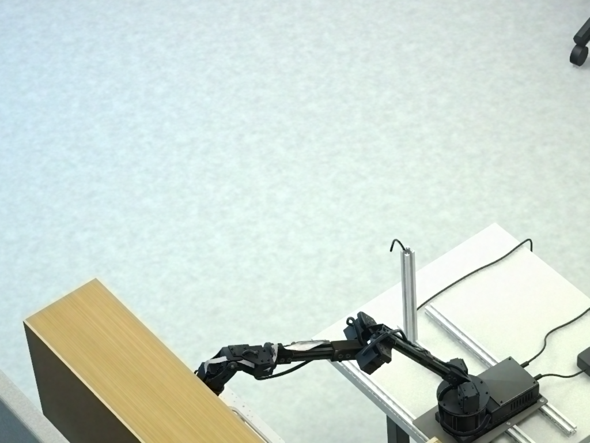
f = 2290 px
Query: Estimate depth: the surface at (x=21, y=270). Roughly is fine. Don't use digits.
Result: five hundred sixty-seven centimetres
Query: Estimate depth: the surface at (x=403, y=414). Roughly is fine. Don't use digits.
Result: four hundred thirty-seven centimetres
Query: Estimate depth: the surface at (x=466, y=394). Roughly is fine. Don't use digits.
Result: four hundred twenty-one centimetres
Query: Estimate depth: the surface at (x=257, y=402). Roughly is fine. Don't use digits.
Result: five hundred thirty-two centimetres
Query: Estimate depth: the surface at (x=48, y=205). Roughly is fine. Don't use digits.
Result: five hundred eighty-two centimetres
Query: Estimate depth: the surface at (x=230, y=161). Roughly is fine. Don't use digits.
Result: five hundred eighty-nine centimetres
